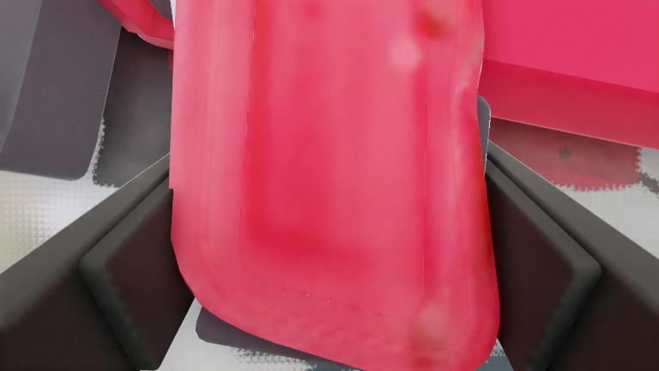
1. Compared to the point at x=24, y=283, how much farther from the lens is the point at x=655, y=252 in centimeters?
It's 6.3 centimetres farther away.
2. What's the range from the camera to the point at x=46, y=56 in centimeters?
The depth is 6.8 centimetres.
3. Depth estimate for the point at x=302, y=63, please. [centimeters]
It's about 5.2 centimetres away.
